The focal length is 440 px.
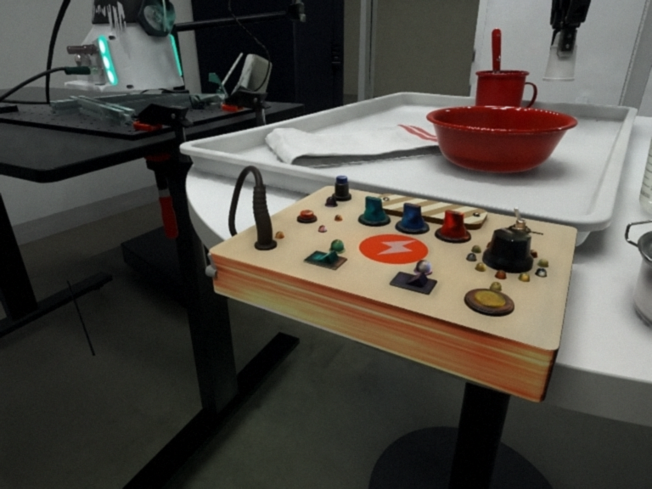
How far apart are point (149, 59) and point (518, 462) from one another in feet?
3.665

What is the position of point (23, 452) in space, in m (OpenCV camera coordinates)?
(-0.714, 0.490, 1.039)

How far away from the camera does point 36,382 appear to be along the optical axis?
1.249m

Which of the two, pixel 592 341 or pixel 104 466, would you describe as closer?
pixel 592 341

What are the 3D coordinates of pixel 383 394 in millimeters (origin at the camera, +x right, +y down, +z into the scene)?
(156, 408, 1199)

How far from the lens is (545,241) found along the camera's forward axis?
0.908ft

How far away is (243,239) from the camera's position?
0.282 m

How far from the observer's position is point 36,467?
3.287ft

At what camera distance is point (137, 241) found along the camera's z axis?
1895 millimetres

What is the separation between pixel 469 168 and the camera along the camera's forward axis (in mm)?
503

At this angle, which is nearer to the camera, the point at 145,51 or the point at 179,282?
the point at 145,51

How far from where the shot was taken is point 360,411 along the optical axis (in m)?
1.145

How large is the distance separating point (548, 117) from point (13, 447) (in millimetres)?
1305

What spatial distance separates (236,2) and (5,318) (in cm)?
149.4

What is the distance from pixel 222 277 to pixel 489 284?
15.4 centimetres

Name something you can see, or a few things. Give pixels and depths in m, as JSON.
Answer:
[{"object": "wooden switch board", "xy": [373, 261], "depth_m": 0.253}, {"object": "red bowl", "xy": [471, 135], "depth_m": 0.463}, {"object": "steel pot", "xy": [643, 282], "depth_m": 0.246}, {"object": "red mug", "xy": [511, 95], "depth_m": 0.778}, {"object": "spoon", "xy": [496, 35], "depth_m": 0.837}]

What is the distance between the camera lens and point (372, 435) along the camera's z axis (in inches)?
42.31

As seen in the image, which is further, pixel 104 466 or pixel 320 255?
pixel 104 466
